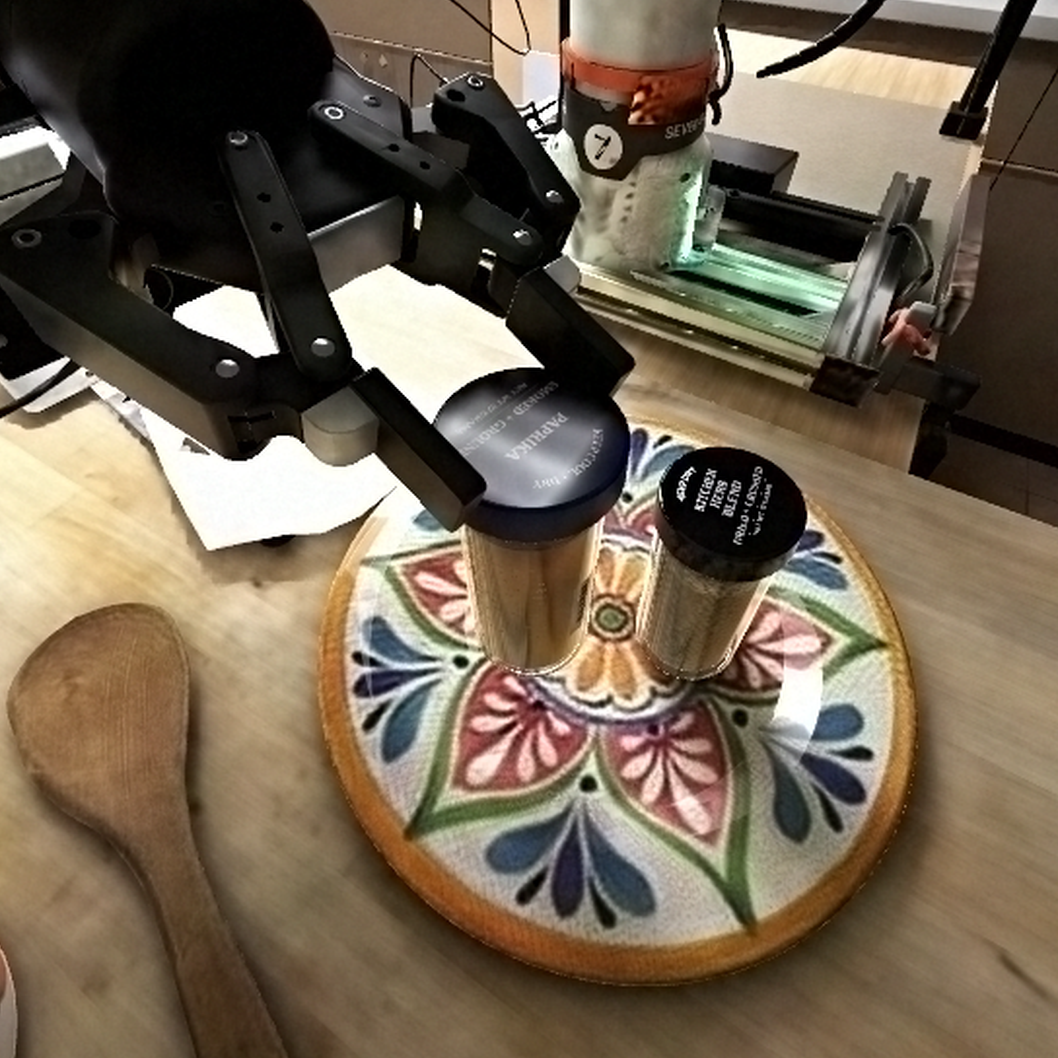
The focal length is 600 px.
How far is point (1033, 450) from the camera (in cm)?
162.6
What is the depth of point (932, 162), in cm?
82.0
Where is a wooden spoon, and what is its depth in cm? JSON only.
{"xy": [123, 724], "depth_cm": 25.6}
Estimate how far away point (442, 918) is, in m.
0.218
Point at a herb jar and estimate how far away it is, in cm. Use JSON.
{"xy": [673, 598], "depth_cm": 22.9}
